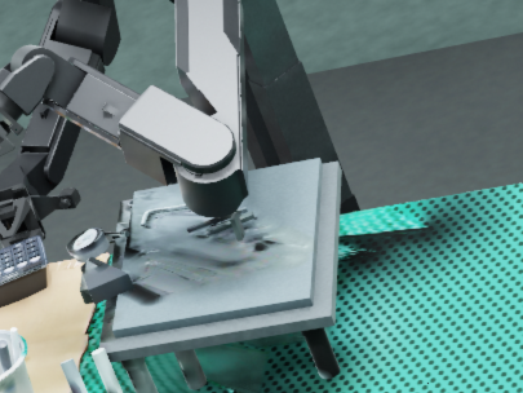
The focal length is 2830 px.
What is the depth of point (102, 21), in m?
4.642
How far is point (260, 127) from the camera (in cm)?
451.0
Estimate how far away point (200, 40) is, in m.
3.941
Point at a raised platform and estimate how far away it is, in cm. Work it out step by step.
Pixel: (203, 291)
Edges: (104, 308), (336, 265)
Span in the image = √((336 − 104)² + (308 − 265)²) = 236 px
Actual span ≈ 34.2 cm
Depth = focal length × actual span ÷ span in the image = 2830 × 34.2 ÷ 236 = 410.1 cm
